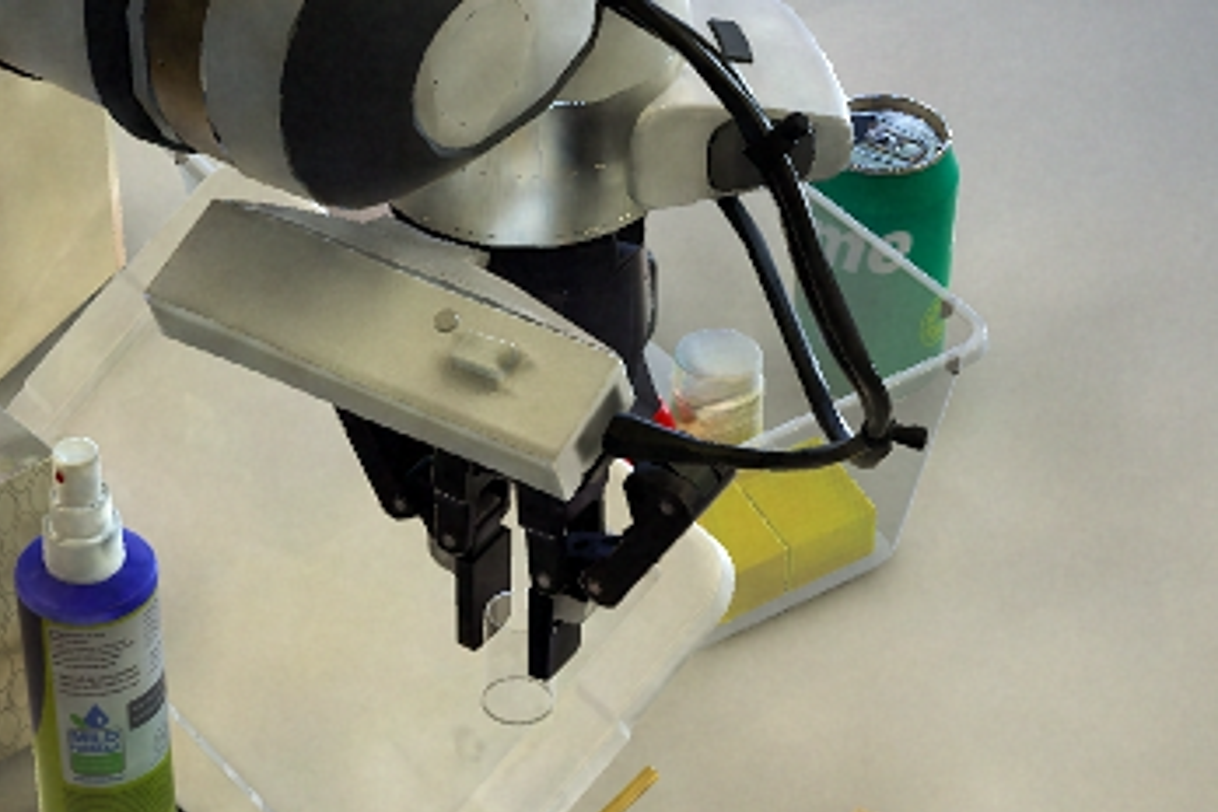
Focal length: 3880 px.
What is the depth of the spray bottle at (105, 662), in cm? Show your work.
Real size ~ 4.9 cm
Opposite edges: (24, 668), (163, 658)
Size in pixels = sqrt((163 - 24)**2 + (668 - 658)**2) = 139 px
Distance from the camera = focal length * real size / size in pixels = 3880 * 4.9 / 139 = 136.8 cm
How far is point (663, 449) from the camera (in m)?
1.003
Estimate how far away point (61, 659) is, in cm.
135.5
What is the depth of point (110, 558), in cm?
134.2
